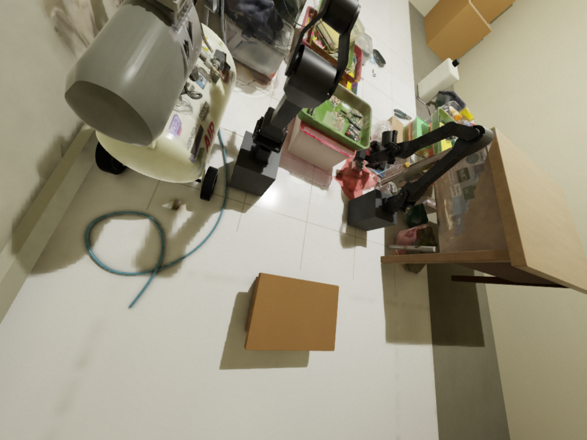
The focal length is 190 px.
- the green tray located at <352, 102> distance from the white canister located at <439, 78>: 126.3 centimeters
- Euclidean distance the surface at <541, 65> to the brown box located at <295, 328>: 275.0 centimeters
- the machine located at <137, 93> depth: 27.4 centimeters
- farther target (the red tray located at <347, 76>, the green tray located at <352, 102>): the red tray
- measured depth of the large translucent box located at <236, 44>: 85.0 centimeters
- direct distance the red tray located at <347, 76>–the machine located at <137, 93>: 119.3 centimeters
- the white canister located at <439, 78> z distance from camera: 153.2 centimeters
